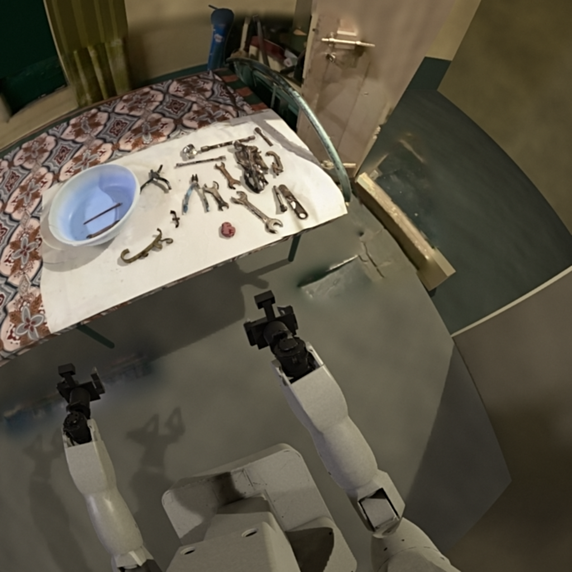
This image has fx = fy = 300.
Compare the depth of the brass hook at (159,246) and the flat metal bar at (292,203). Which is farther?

the flat metal bar

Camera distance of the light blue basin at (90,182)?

82.3 centimeters

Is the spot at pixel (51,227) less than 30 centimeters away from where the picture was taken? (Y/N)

N

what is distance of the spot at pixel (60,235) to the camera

69.1 centimeters

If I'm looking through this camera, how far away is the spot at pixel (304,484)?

81.8 centimeters

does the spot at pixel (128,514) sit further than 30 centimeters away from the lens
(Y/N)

Y

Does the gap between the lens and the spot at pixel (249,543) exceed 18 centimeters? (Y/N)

Y

